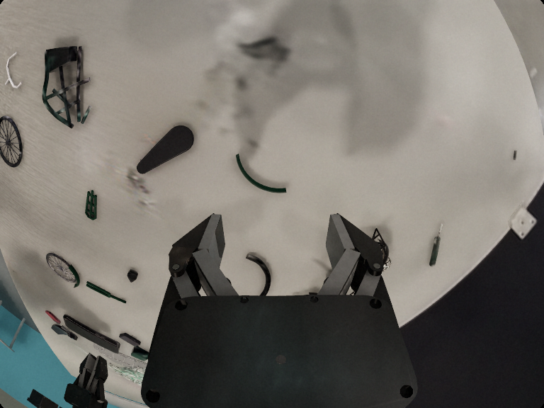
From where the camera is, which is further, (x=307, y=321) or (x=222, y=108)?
(x=222, y=108)

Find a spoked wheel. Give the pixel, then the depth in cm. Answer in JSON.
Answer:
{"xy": [62, 268], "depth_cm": 25.5}

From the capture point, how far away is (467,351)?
244 millimetres

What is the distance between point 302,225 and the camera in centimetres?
23.2

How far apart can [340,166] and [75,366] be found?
149.2cm

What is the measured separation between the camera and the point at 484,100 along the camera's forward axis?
0.16 m

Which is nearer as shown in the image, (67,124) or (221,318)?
(221,318)

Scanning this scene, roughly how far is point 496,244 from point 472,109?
1.017 ft

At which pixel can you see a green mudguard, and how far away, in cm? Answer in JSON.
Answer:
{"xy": [275, 190], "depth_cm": 20.5}

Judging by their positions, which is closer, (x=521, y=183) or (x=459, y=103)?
(x=459, y=103)

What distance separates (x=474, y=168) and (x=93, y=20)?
424mm

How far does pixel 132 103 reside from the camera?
156 mm

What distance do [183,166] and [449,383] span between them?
1.729 ft

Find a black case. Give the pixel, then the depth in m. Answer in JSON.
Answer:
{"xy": [164, 147], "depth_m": 0.175}

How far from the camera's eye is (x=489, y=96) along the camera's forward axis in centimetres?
15.7

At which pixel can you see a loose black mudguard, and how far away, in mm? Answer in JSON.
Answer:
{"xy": [269, 280], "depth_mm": 265}

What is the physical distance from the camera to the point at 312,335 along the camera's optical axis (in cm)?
6.2

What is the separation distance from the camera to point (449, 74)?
0.15m

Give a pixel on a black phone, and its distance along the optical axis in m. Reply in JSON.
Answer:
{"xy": [83, 329], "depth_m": 0.354}

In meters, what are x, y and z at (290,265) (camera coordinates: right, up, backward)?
(0.021, -0.071, -0.262)

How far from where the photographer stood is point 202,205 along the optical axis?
0.21 meters

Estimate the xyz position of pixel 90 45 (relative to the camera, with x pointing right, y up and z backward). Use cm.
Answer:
(-15.4, 13.4, -12.1)
